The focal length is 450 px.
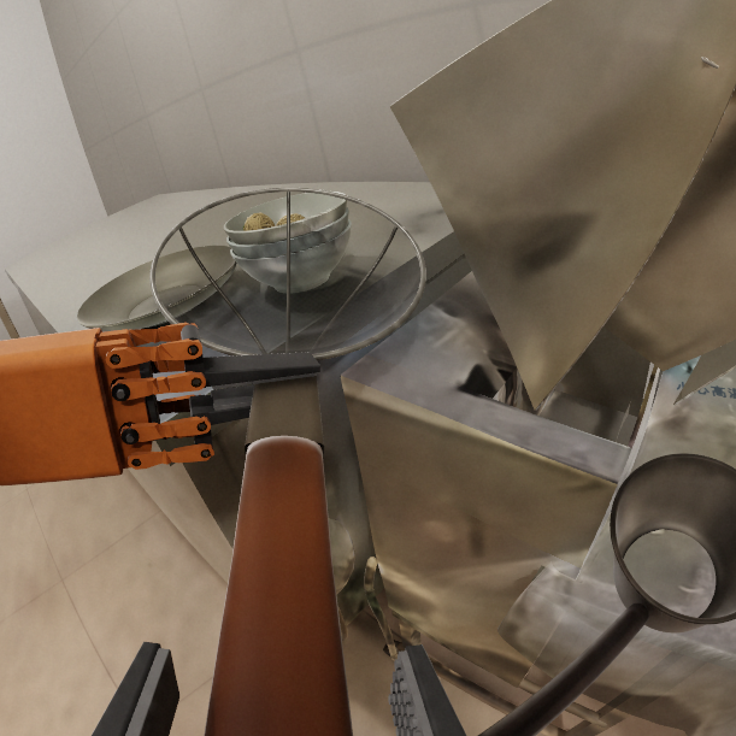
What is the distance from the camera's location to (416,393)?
0.363 m

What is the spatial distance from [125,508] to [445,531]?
4.277 feet

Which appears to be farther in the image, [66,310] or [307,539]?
[66,310]

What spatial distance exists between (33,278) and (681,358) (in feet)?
4.937

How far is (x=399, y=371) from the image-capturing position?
39.1 centimetres

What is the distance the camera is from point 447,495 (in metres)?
0.389

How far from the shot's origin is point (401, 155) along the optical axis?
1.145 metres

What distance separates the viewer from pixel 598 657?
21.0 cm

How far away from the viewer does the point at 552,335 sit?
0.988 feet

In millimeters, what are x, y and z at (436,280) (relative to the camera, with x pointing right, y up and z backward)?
(110, 137, -700)

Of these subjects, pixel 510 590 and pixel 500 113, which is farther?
pixel 510 590

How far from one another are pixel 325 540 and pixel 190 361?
5.03 inches

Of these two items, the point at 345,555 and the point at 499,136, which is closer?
the point at 499,136

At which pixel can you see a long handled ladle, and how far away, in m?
(735, 551), 0.279 m

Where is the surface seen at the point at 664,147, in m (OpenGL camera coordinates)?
(0.167, 0.114, -0.190)

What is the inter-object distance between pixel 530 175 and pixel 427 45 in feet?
2.954

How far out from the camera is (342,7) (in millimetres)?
944

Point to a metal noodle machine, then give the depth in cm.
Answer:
[655, 190], 20.4 cm

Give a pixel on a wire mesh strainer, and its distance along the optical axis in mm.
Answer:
[277,622], 112 mm

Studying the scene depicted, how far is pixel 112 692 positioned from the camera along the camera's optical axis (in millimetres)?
785
